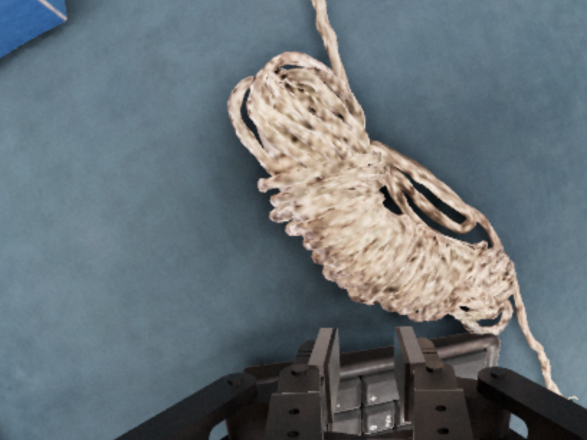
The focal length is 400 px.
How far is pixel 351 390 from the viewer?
17.7 centimetres

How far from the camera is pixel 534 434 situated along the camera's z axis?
7.4 cm

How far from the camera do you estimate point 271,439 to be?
0.072 meters

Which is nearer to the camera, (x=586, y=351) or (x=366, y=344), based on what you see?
(x=366, y=344)

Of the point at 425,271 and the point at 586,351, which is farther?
the point at 586,351

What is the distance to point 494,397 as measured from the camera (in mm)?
90

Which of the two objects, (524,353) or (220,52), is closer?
(220,52)

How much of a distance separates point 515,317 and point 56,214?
0.257 metres

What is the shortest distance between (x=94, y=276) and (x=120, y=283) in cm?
1.4

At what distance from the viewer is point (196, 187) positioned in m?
0.176

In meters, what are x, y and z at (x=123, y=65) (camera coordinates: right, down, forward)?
(-0.078, -0.071, 0.163)

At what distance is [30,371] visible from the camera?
0.176 metres

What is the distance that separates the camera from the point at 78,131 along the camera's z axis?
0.540ft

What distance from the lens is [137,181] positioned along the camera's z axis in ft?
0.565

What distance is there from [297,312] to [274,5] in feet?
0.479

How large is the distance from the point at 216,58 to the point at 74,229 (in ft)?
0.323

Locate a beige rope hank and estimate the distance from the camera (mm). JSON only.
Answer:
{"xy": [308, 173], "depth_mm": 148}

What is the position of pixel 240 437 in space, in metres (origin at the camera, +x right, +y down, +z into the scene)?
(-0.018, 0.062, 0.105)
